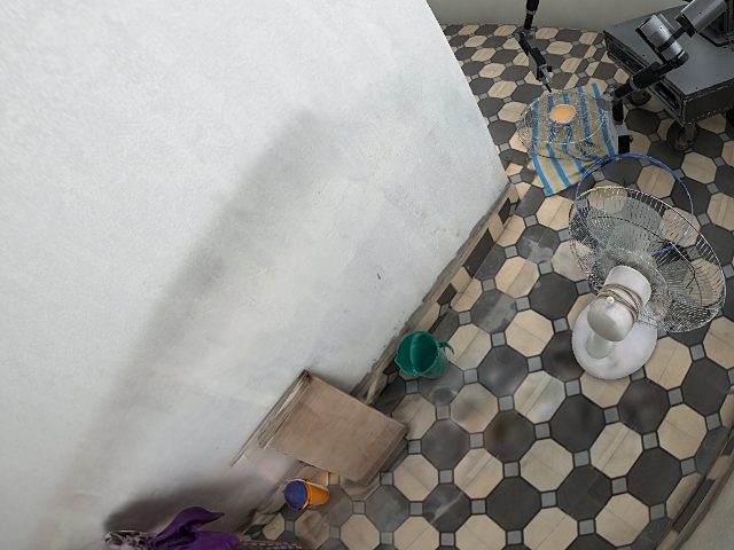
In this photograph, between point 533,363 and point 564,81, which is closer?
point 533,363

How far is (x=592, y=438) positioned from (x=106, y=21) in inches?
56.50

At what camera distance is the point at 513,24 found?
74.06 inches

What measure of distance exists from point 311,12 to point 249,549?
1.443m

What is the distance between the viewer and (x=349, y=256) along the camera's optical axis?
0.917 metres

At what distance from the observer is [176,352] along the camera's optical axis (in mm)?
718

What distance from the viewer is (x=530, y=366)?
1048mm

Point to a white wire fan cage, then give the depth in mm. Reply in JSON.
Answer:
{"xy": [564, 109], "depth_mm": 1309}

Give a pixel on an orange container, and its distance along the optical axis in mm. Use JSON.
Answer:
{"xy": [317, 496], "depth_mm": 1120}

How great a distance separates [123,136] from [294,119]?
1.068 ft

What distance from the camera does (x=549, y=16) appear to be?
1.630 m

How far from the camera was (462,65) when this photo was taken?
192.1 cm

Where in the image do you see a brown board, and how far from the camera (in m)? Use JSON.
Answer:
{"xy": [343, 442], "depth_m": 1.063}

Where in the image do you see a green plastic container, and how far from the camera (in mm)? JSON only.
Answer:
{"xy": [426, 361], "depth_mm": 1245}

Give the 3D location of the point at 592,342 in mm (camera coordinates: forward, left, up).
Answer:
(898, -636, -189)

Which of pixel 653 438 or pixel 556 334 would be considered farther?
pixel 556 334

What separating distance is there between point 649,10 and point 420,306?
188.9 centimetres

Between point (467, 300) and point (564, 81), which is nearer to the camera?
point (467, 300)

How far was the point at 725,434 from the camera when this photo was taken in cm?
60.7

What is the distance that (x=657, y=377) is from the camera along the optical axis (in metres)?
0.808

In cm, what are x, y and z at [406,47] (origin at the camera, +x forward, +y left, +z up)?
(74.0, -9.2, 52.7)
